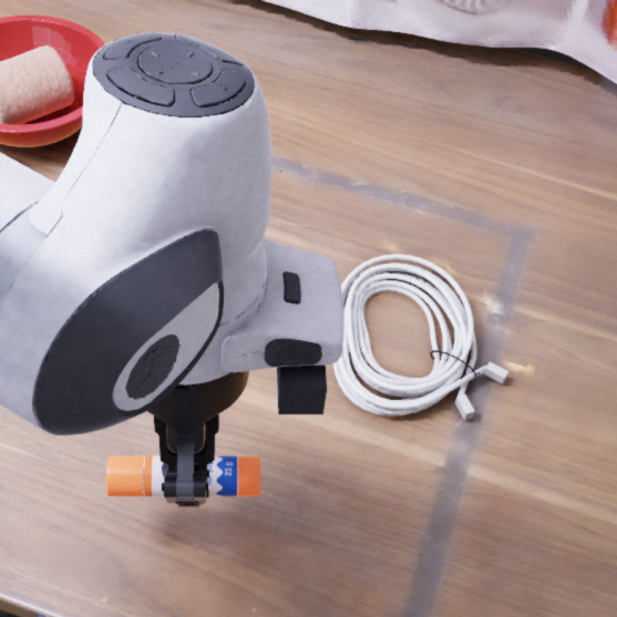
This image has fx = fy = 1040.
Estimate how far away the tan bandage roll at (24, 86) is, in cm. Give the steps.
Physical size ≈ 5.8 cm
Opposite edges: (14, 57), (36, 119)
Apparent size = √((36 - 14)² + (119 - 57)²) = 66 px
Depth = focal length × physical size / apparent size = 1040 × 5.8 / 66 = 91.4 cm
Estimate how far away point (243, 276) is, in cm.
51.2
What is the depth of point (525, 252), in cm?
94.3
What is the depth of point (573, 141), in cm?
103.5
